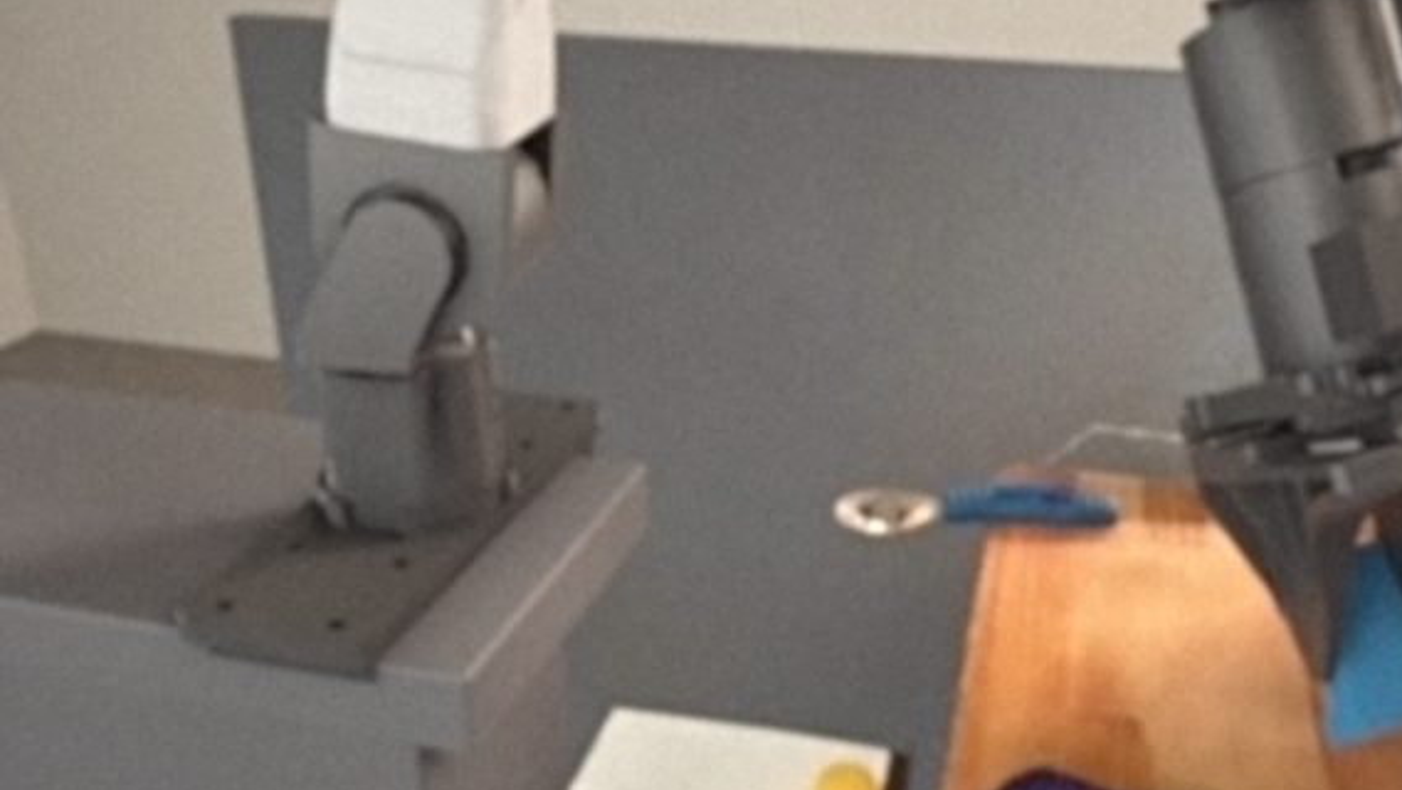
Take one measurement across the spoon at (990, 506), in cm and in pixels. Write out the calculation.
Real size ≈ 13.4 cm
Opposite edges: (834, 508), (1118, 505)
Apparent size = √((1118 − 834)² + (508 − 505)²) = 284 px
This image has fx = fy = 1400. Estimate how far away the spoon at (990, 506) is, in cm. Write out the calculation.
Distance = focal length × real size ÷ apparent size = 1400 × 13.4 ÷ 284 = 66.1 cm
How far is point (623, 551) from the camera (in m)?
0.56
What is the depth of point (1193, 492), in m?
0.70
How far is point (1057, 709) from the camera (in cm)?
53.4
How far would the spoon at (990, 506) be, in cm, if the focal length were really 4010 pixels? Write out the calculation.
Distance = focal length × real size ÷ apparent size = 4010 × 13.4 ÷ 284 = 189.2 cm
